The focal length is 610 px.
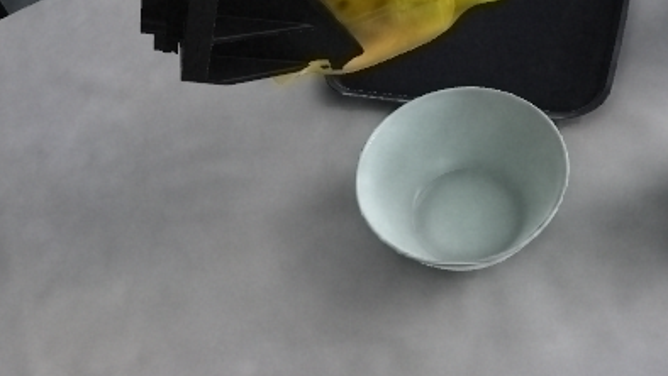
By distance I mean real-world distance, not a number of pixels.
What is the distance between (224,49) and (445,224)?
17.8 cm

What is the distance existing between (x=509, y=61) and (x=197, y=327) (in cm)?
28.4

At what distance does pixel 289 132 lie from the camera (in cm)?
46.9

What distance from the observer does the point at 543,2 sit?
1.506 ft

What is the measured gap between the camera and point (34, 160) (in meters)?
0.54

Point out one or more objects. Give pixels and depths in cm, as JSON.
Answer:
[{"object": "pale green bowl", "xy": [475, 165], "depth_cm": 38.9}]

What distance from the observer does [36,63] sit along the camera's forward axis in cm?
62.2

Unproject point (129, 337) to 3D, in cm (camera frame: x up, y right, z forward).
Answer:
(-10.1, -13.7, 41.0)

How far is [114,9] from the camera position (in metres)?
0.63

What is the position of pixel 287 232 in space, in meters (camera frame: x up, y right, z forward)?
(-0.031, -0.032, 0.418)

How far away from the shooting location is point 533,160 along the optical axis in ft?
1.16

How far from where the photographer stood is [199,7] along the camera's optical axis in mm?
235

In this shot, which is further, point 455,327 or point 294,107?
point 294,107

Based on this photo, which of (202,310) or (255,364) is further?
(202,310)

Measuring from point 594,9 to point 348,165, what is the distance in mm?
209

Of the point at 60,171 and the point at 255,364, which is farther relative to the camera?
the point at 60,171

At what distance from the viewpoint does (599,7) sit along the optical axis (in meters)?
0.44

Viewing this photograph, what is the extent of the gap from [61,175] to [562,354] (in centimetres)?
41.6
